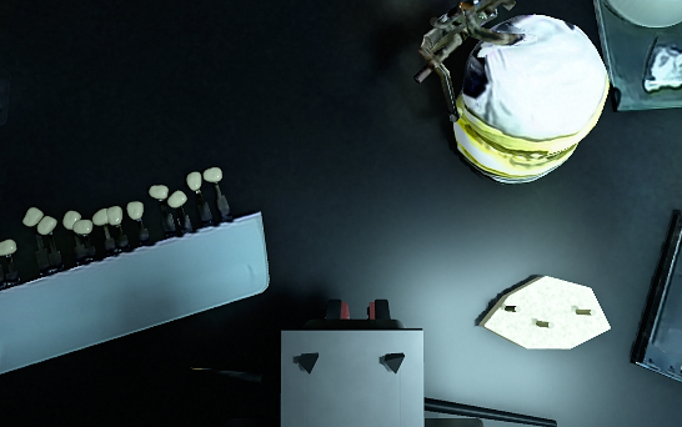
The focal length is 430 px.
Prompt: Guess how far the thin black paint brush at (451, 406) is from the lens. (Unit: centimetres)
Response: The thin black paint brush at (451, 406) is at a depth of 21.4 centimetres.

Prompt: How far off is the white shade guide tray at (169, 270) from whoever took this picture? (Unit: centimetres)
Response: In camera coordinates, the white shade guide tray at (169, 270) has a depth of 23.4 centimetres.

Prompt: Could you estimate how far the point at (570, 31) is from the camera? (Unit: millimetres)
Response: In this image, the depth of the point at (570, 31) is roughly 195 millimetres.

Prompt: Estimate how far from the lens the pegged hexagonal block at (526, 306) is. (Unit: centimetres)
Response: The pegged hexagonal block at (526, 306) is at a depth of 21.6 centimetres.

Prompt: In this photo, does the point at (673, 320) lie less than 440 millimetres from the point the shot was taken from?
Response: yes

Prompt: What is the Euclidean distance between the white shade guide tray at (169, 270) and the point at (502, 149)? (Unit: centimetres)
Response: distance from the white shade guide tray at (169, 270) to the point at (502, 149) is roughly 18.1 centimetres

